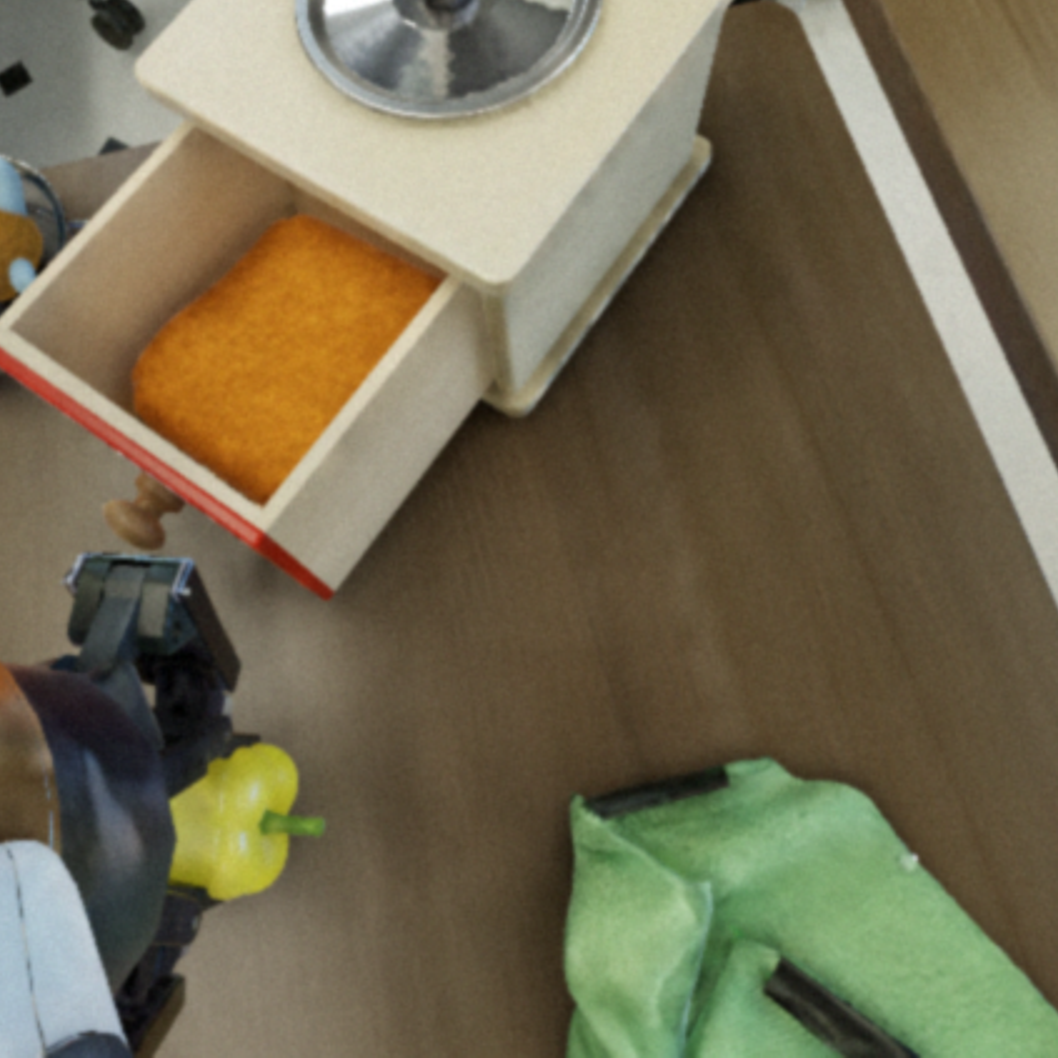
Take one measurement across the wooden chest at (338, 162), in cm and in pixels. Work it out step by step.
Real size ~ 18.5 cm
Opposite edges: (160, 33), (582, 338)
Size in pixels = sqrt((582 - 160)**2 + (338 - 33)**2) = 521 px
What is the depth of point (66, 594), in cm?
34.4
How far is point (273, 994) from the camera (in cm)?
29.4
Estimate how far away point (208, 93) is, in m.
0.276
